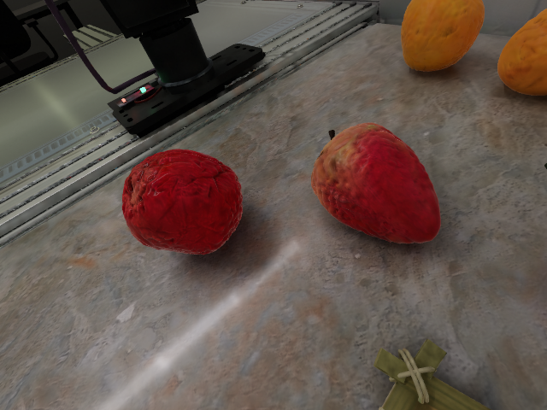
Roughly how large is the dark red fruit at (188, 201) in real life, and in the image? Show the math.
True size ≈ 6.8 cm
Edge pixels: (123, 193), (242, 209)
Size in pixels = √((242 − 123)² + (209 − 193)²) = 120 px
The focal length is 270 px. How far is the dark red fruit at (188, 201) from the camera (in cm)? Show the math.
Depth = focal length × true size ÷ size in pixels = 270 × 6.8 ÷ 120 = 15.3 cm
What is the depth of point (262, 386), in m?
0.126
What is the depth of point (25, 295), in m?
0.193
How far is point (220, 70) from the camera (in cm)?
34.0
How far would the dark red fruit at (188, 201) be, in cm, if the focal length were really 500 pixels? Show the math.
Depth = focal length × true size ÷ size in pixels = 500 × 6.8 ÷ 120 = 28.3 cm
